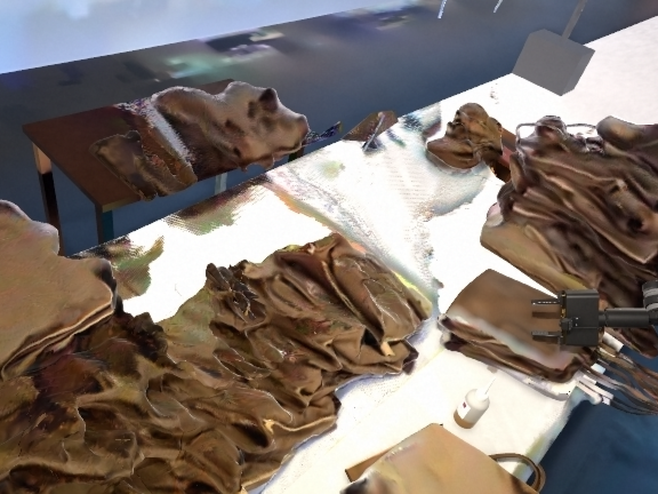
Input: Depth to the squeeze bottle at (471, 411), please.
Output: 1.30 metres
Input: Depth-wise, how much farther is point (384, 308) than point (265, 388)?
Output: 0.23 metres
Input: I need to know: is point (522, 196) over 3 metres from the camera? Answer yes or no.
Output: No
Input: Can you tell how far point (134, 452) is from the camera?
Output: 0.92 metres
